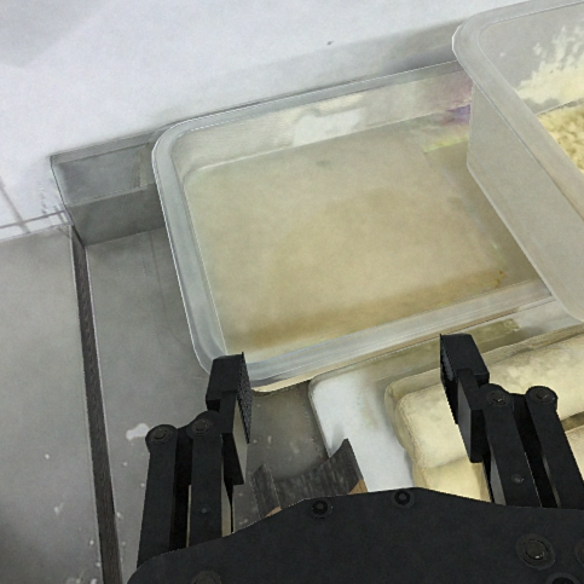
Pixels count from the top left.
Q: L/R offset to pixel (253, 501) from the tips? A rough figure will do.
A: Left: 0.05 m
Q: Find which of pixel (255, 235) and pixel (22, 449) is closer to the robot's fingertips.
A: Pixel (255, 235)
Q: Does the robot need to move its hand up or down, as its camera sees things, to point at pixel (253, 501)?
A: Down
